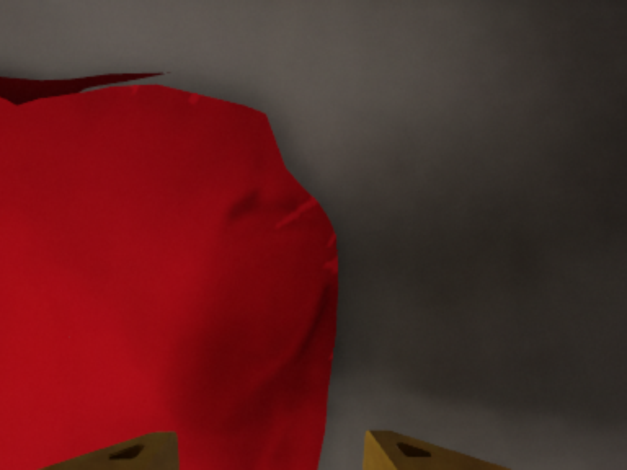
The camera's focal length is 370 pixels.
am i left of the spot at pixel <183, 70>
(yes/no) no
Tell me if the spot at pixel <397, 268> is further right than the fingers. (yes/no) yes
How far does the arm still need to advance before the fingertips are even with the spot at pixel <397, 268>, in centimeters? 2.2 cm
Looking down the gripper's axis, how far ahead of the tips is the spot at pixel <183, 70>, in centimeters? 3.6 cm
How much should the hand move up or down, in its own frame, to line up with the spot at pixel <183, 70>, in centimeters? up by 8.7 cm
